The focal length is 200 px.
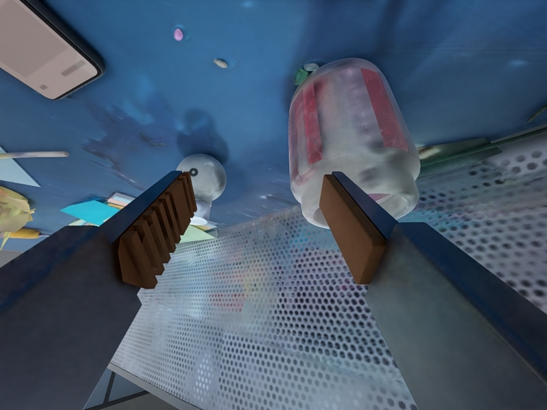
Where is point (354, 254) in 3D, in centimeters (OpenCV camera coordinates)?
(2.0, 1.2, 4.9)

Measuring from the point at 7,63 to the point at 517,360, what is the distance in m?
0.290

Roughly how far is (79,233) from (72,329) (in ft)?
0.048

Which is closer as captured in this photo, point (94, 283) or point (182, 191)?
point (94, 283)

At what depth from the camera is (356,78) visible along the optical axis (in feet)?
0.449

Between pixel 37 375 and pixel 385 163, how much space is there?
13.9cm

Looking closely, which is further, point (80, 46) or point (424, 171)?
point (424, 171)

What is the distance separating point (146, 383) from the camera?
1.640ft

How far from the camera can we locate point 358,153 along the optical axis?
11.3 centimetres

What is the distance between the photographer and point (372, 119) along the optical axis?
0.119m

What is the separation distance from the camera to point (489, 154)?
0.233m

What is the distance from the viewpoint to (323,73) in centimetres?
15.0

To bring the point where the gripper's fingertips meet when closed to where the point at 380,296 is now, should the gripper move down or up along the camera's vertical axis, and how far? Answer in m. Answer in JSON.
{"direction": "down", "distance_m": 0.026}

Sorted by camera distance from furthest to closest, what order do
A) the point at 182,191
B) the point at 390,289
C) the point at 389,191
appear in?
the point at 389,191 → the point at 182,191 → the point at 390,289

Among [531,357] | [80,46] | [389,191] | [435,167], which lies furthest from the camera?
[435,167]

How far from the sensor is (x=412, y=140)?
0.125 meters

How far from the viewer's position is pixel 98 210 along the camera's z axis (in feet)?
1.311

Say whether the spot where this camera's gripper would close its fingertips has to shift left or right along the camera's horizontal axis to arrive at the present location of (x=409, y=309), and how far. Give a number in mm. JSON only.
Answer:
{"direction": "right", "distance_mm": 30}

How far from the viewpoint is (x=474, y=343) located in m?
0.024

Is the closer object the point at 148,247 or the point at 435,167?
the point at 148,247

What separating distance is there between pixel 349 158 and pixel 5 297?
126mm

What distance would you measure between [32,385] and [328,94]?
16.7 cm

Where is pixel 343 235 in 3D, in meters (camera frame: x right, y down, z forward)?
(0.020, 0.009, 0.055)

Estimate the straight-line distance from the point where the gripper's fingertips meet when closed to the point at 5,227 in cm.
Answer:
53.3

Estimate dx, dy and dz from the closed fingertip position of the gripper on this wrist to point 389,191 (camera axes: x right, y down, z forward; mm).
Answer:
(72, -2, 37)

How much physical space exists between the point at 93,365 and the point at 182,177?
4.8 cm

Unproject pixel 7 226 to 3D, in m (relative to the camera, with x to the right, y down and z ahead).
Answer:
(-0.466, 0.038, 0.342)
